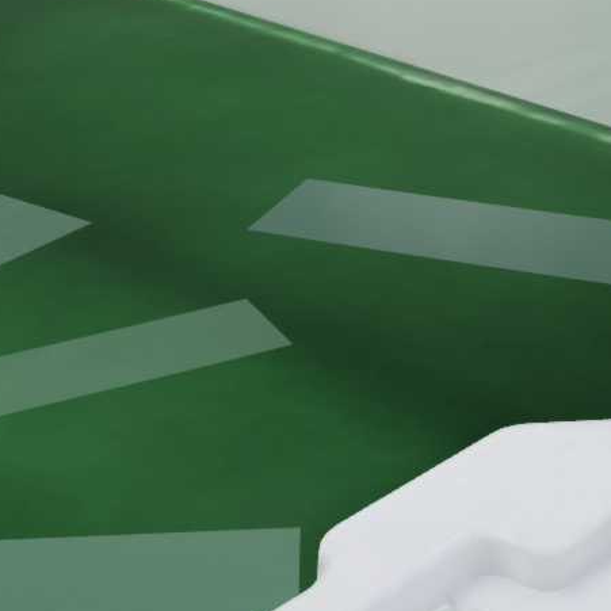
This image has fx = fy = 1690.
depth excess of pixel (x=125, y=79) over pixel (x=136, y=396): 11.8 cm
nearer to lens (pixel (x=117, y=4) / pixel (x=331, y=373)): pixel (x=331, y=373)
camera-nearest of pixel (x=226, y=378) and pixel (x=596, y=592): pixel (x=596, y=592)
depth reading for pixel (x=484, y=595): 15.3 cm
